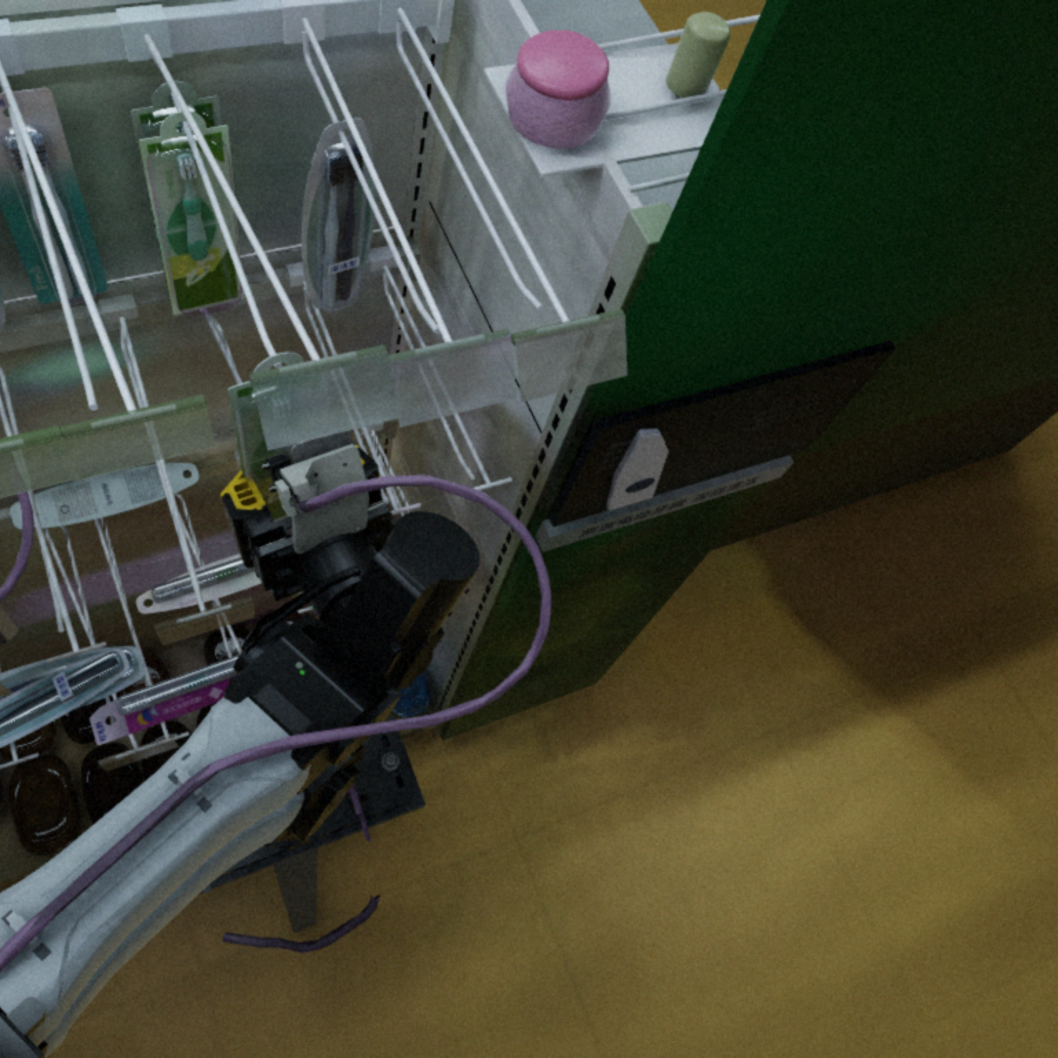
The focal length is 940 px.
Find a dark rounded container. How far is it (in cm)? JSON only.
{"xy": [39, 820], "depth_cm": 153.0}
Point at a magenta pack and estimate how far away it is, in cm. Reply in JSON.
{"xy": [126, 707], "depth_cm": 105.6}
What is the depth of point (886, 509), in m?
2.31
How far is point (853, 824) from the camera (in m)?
1.93
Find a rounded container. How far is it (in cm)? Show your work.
Location: (569, 109)
Opposite edges: (505, 89), (609, 89)
Apparent size = 609 - 505 = 104 px
Physical size ≈ 7.3 cm
Distance = focal length * physical size / apparent size = 940 * 7.3 / 104 = 66.0 cm
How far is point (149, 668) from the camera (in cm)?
166.9
